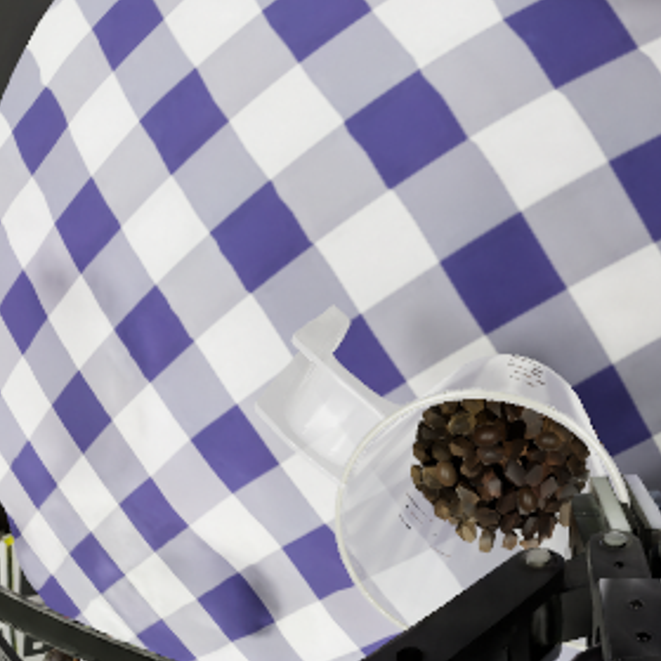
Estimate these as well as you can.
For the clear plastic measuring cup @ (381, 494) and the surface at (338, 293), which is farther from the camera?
the surface at (338, 293)

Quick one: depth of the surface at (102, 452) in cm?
about 35.5 cm

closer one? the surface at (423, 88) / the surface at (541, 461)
the surface at (541, 461)

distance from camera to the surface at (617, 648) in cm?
about 6.7 cm

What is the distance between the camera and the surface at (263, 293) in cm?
about 29.0 cm

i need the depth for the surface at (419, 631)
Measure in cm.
about 8.7 cm

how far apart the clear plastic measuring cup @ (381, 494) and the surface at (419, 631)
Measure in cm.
about 9.4 cm

